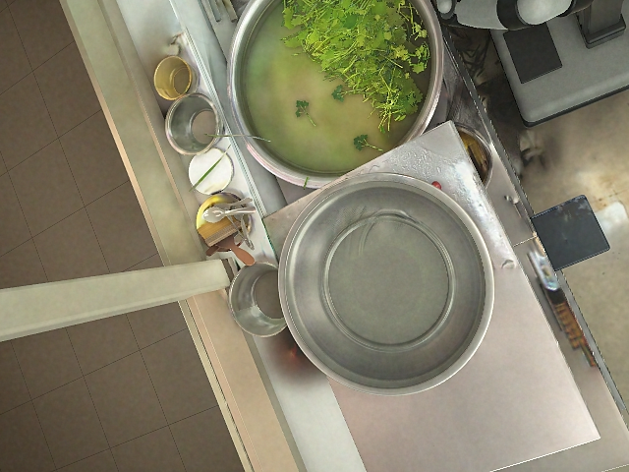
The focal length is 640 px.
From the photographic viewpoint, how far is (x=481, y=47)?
8.363 feet

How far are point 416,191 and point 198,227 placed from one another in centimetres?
69.3

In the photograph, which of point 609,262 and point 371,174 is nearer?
point 371,174

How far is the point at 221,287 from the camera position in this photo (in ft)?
5.913

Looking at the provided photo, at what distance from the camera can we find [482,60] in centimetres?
255.0

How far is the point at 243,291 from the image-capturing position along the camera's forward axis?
186.6 cm

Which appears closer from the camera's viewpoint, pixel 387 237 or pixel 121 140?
pixel 387 237

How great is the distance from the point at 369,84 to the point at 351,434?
3.230 feet

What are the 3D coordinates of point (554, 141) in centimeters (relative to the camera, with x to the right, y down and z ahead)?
(92.6, -36.5, 245.8)

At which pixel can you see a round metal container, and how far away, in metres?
(185,122), 1.937 metres

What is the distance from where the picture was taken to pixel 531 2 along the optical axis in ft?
4.147

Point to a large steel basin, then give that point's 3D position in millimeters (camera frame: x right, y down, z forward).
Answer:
(265,81), at (-147, -468, 1934)

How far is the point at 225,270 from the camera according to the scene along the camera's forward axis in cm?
184.5

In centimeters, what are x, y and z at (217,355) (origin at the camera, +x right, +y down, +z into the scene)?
(-25.4, 31.4, 168.0)

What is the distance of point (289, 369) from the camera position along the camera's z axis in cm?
185.6

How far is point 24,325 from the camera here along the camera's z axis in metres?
1.154

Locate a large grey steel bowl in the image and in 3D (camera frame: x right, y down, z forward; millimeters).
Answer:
(403, 311), at (219, 186, 1577)

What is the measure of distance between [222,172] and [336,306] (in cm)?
52.9

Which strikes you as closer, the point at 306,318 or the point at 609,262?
the point at 306,318

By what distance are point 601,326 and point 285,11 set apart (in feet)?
5.373

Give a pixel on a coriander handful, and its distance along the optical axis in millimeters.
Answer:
(396, 71), 1777 millimeters
